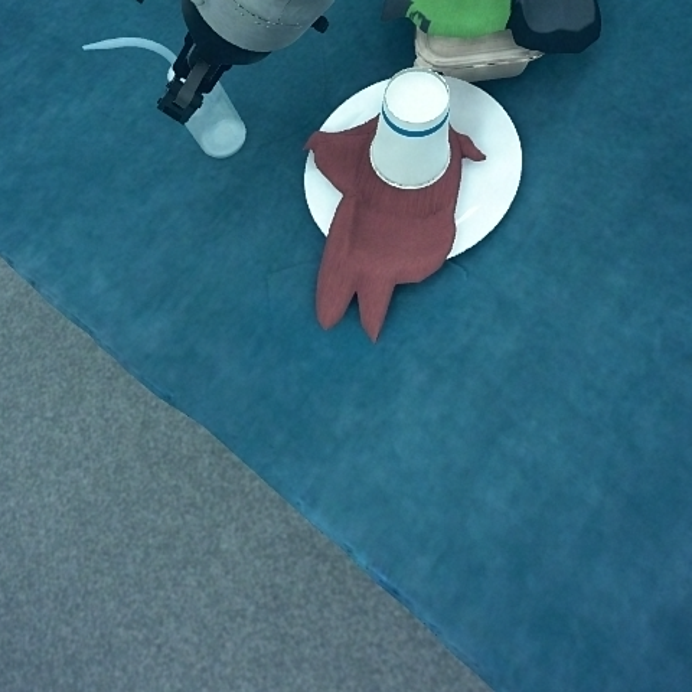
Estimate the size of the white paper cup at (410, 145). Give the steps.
True span ≈ 10.2 cm
Edges: (410, 68), (410, 188)
Apparent span = 188 − 68 = 120 px
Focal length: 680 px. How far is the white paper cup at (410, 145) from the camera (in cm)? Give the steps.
Depth = focal length × true span ÷ apparent span = 680 × 10.2 ÷ 120 = 57.8 cm
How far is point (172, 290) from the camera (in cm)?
67.6
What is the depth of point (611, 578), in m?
0.515
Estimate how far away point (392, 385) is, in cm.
59.7
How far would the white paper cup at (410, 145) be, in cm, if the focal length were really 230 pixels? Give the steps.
Depth = focal length × true span ÷ apparent span = 230 × 10.2 ÷ 120 = 19.6 cm
